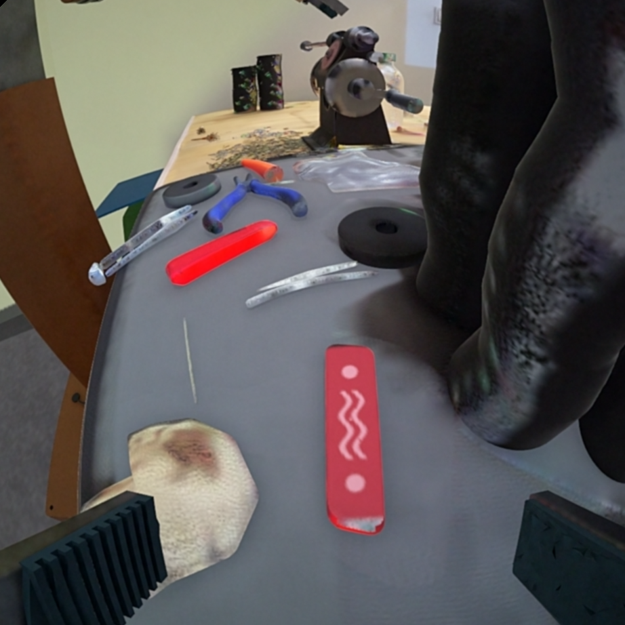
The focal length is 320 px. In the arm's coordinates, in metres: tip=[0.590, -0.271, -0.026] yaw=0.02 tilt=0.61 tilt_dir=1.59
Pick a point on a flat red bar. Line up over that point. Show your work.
Flat red bar: at (360, 449)
Spot straight below the gripper: (336, 562)
Gap right in the picture ≈ 0.008 m
Gap up in the picture ≈ 0.040 m
Picture right, in the arm's axes = (cos(yaw), sin(yaw)) = (cos(0.02), sin(0.02)) = (1.000, 0.020)
Picture up, in the arm's axes = (-sin(yaw), cos(yaw)) = (-0.020, 1.000)
Move = gap right × picture right + gap up × picture up = 0.008 × (1.000, 0.020) + 0.040 × (-0.020, 1.000) = (0.007, 0.040) m
New position = tip + move = (0.590, -0.271) + (0.007, 0.040) = (0.597, -0.231) m
Distance to move = √(0.007² + 0.040²) = 0.041 m
Lined up before the move (within 0.02 m)? 0.041 ≥ 0.02, so no
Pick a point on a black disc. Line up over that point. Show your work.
Black disc: at (391, 226)
Spot straight below the gripper: (336, 562)
Gap right in the picture ≈ 0.037 m
Gap up in the picture ≈ 0.192 m
Picture right, in the arm's axes = (cos(yaw), sin(yaw)) = (cos(0.02), sin(0.02)) = (1.000, 0.020)
Picture up, in the arm's axes = (-sin(yaw), cos(yaw)) = (-0.020, 1.000)
Move = gap right × picture right + gap up × picture up = 0.037 × (1.000, 0.020) + 0.192 × (-0.020, 1.000) = (0.033, 0.193) m
New position = tip + move = (0.590, -0.271) + (0.033, 0.193) = (0.623, -0.078) m
Distance to move = √(0.033² + 0.193²) = 0.196 m
Lined up before the move (within 0.02 m)? 0.196 ≥ 0.02, so no
